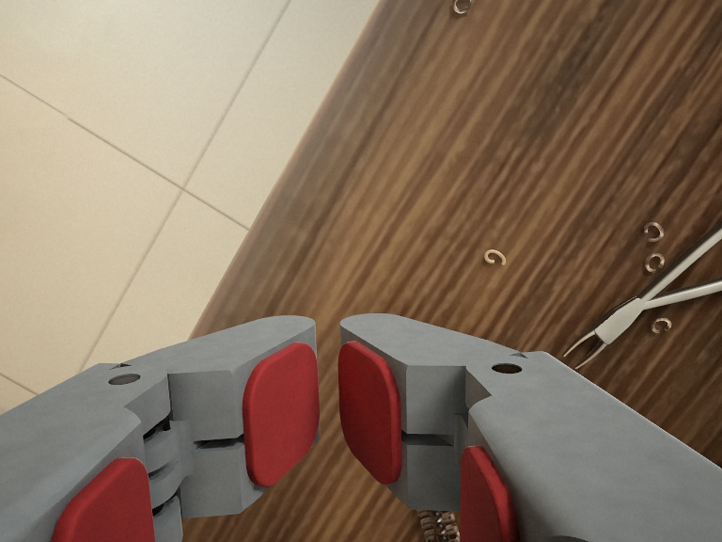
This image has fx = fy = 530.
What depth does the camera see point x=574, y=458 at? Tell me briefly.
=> Maybe 7.2 cm.
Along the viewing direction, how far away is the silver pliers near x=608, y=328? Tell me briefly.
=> Roughly 18.6 cm from the viewpoint.
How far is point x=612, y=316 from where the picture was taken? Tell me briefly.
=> 18.5 cm or so.
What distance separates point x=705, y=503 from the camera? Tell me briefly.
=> Point x=705, y=503 sits about 6.1 cm away.
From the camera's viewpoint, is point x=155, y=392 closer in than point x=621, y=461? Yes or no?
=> no
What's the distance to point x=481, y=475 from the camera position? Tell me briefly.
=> Approximately 7.4 cm.
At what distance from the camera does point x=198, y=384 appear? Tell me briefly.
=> It's roughly 11.3 cm from the lens.
